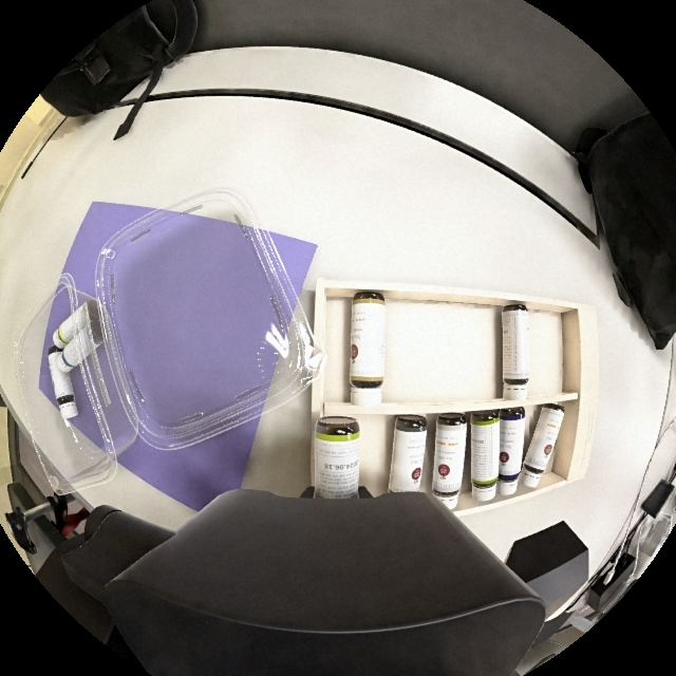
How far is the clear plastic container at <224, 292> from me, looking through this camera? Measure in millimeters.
165mm.

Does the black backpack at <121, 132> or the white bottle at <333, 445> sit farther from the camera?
The black backpack.

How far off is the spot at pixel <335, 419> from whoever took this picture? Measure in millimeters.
138mm.

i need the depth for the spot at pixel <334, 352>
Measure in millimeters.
200mm.

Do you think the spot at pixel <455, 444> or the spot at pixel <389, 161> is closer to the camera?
The spot at pixel <455, 444>.

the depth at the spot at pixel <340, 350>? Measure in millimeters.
200mm.

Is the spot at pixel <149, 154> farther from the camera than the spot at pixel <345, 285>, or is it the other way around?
The spot at pixel <149, 154>.

